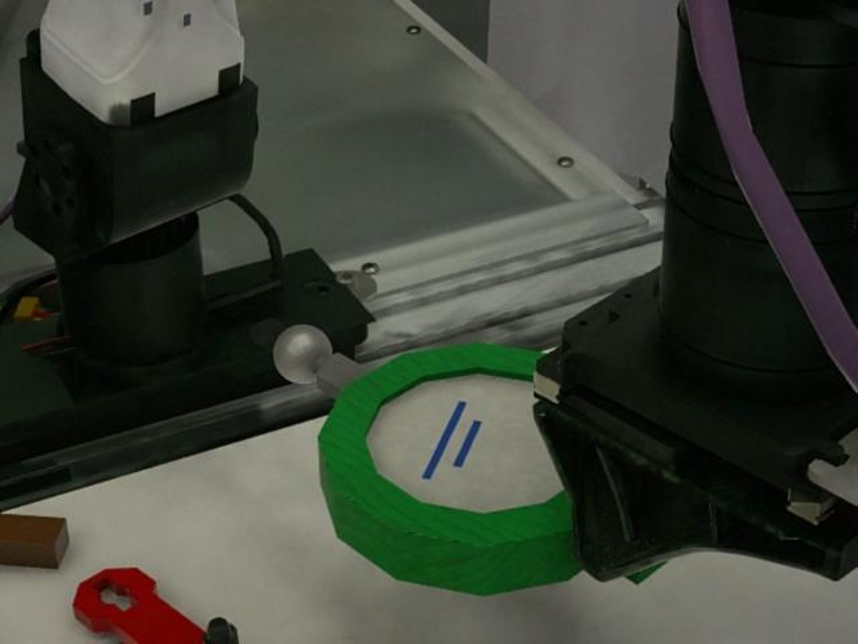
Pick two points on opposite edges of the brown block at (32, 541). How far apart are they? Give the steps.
Real size ≈ 2.0 cm
Edge pixels: (31, 567), (35, 515)
Apparent size = sqrt((35 - 31)^2 + (567 - 515)^2) = 52 px
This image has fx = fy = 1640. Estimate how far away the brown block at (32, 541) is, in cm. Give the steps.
Depth = focal length * real size / apparent size = 1640 * 2.0 / 52 = 63.1 cm
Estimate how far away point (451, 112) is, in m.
0.943
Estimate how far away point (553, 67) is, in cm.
93.3
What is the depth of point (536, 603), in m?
0.614
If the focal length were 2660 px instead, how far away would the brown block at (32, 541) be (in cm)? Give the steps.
Depth = focal length * real size / apparent size = 2660 * 2.0 / 52 = 102.3 cm
